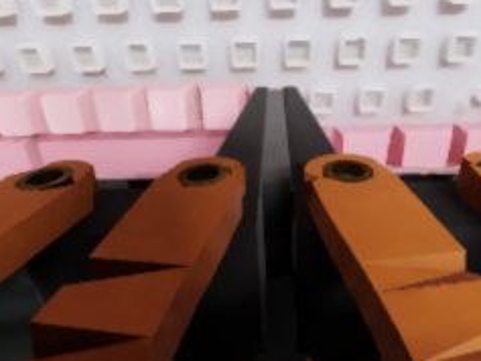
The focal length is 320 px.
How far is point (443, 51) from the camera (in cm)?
11.6
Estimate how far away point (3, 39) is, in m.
0.114
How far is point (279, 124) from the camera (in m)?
0.072
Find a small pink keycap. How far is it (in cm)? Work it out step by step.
Position in the image: (57, 102)
Edges: (69, 87), (71, 133)
Span in the image = √((71 − 69)² + (133 − 87)²) = 46 px
Actual span ≈ 1.7 cm
Depth = focal length × actual span / span in the image = 320 × 1.7 / 46 = 11.8 cm
